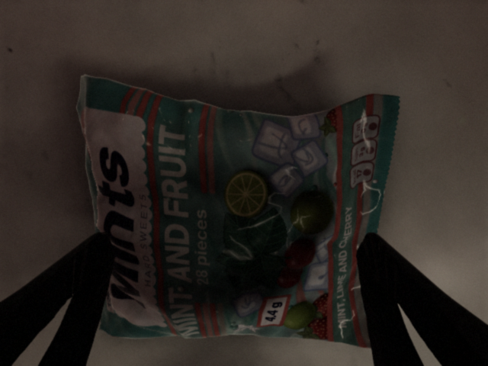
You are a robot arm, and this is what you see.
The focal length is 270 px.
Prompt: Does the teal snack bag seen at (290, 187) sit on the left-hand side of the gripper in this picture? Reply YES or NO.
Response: NO

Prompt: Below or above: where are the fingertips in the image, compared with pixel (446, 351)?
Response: above

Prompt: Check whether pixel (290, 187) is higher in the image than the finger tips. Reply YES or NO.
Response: YES

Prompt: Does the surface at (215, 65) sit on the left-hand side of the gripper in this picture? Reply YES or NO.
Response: YES

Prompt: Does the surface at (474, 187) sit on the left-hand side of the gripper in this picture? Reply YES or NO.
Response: NO

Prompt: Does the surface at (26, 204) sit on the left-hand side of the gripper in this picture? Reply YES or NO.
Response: YES

